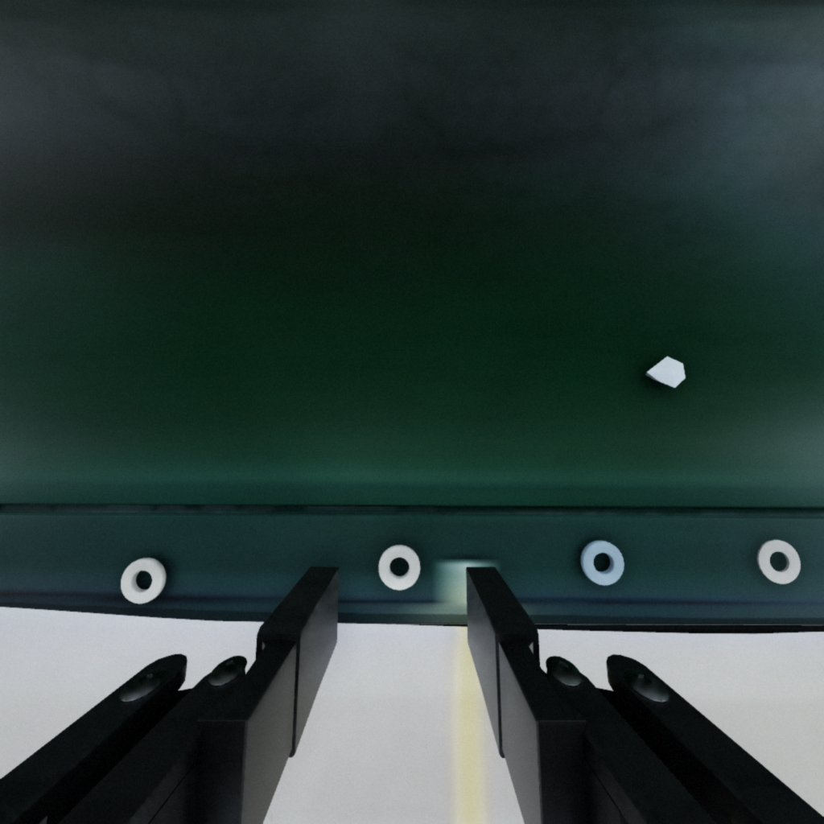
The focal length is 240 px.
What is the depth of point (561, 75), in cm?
11.2
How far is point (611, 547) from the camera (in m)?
0.08
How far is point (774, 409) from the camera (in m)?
0.10
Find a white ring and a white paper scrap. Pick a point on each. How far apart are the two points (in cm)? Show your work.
White ring: at (388, 580), depth: about 8.0 cm
White paper scrap: at (676, 373), depth: about 9.3 cm
Offset across the image: about 13.1 cm
Depth offset = 9.3 - 8.0 = 1.3 cm
Straight-line distance = sqrt(offset across the image^2 + depth offset^2) = sqrt(13.1^2 + 1.3^2) = 13.2 cm
